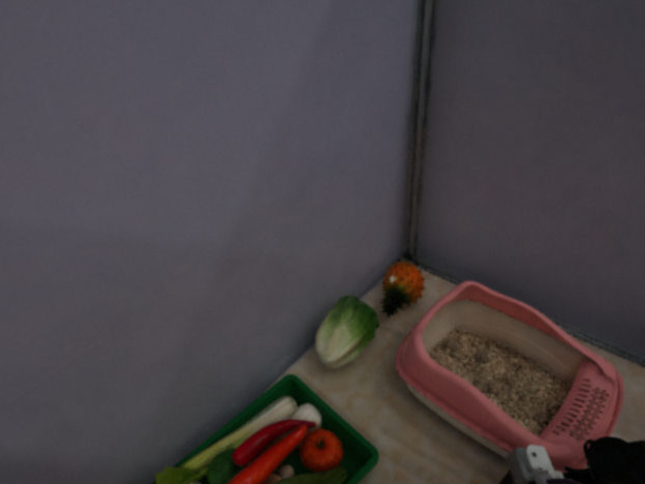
the red chili pepper located at (268, 435) depth value:
29 inches
measured depth of point (16, 467):
21 inches
Euclidean distance point (146, 258) to the red chili pepper located at (268, 435):
15 inches
farther object (point (212, 319) | point (146, 258)):
Point (212, 319)
camera-to-point (640, 407) distance:
32 inches
point (446, 97) observed depth:
38 inches
depth at point (166, 481):
26 inches
distance camera to point (566, 442):
27 inches
